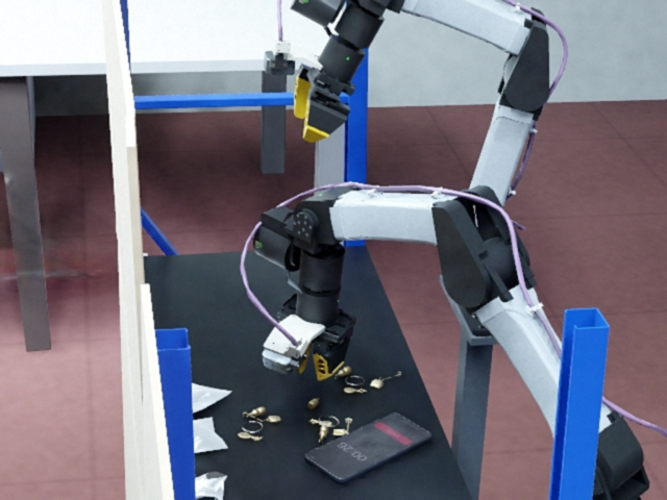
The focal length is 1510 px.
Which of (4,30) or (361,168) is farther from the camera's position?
(4,30)

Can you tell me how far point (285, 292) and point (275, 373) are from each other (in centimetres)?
25.1

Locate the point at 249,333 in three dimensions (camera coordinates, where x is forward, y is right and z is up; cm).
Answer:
(225.9, -12.5, -12.5)

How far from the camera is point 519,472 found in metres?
3.280

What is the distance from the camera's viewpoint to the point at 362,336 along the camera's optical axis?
2262 mm

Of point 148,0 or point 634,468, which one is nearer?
point 634,468

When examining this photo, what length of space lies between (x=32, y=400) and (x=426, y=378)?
927mm

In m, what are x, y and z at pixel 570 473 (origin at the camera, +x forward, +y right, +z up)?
(1.395, 0.219, -0.206)

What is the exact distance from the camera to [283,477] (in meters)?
1.925

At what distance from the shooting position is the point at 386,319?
2314 mm

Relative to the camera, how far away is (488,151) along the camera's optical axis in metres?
2.216

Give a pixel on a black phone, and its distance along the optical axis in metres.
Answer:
(374, 441), 1.990 metres

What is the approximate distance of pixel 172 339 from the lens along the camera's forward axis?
1.304 meters

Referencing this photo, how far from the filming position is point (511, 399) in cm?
355.0

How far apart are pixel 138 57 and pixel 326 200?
1.582 meters

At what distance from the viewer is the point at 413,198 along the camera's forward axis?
1831 mm

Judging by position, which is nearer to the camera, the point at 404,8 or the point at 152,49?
the point at 404,8

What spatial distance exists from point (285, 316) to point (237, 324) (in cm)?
28.5
